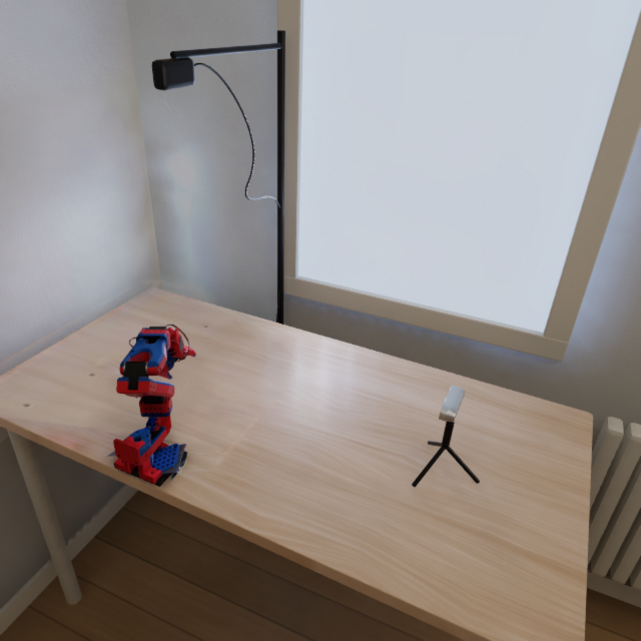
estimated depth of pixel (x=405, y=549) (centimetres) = 83
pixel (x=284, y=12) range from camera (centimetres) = 117
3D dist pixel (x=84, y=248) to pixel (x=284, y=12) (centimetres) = 75
